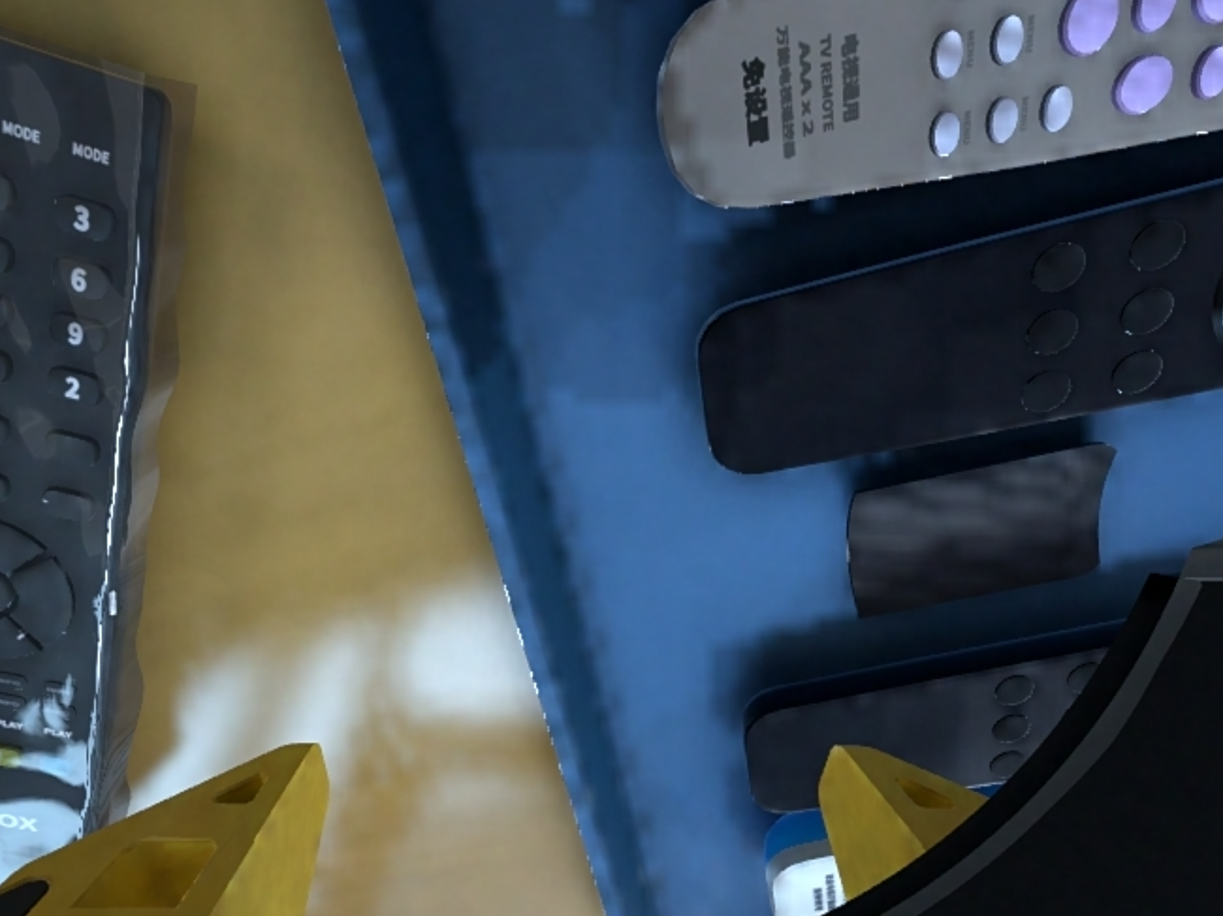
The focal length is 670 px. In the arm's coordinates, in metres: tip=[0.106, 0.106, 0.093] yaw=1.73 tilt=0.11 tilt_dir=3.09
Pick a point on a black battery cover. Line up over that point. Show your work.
Black battery cover: pixel (969, 552)
Going straight down, the gripper lands at: (552, 550)
Gap right in the image: about 0.102 m
Gap up in the image: about -0.003 m
Image right, in the arm's axes = (cos(yaw), sin(yaw)) = (cos(1.73), sin(1.73)) = (-0.159, 0.987)
Image up, in the arm's axes = (-sin(yaw), cos(yaw)) = (-0.987, -0.159)
Move = gap right * image right + gap up * image up = 0.102 * (-0.159, 0.987) + (-0.003) * (-0.987, -0.159) = (-0.013, 0.101) m
Target = tip + move = (0.106, 0.106) + (-0.013, 0.101) = (0.093, 0.207) m
Length of the move = sqrt((-0.013)^2 + 0.101^2) = 0.102 m
Lined up to begin with (within 0.02 m)? 0.102 >= 0.02, so no
